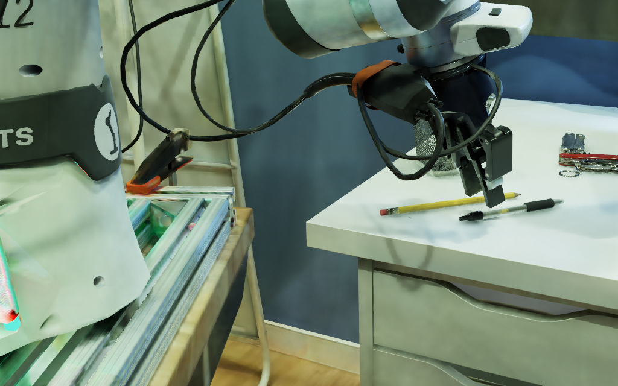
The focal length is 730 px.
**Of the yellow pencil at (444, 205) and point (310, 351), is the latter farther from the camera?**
yep

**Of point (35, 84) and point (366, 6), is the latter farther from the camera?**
yep

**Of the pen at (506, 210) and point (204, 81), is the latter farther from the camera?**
yep

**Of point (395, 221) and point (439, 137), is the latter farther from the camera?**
nope

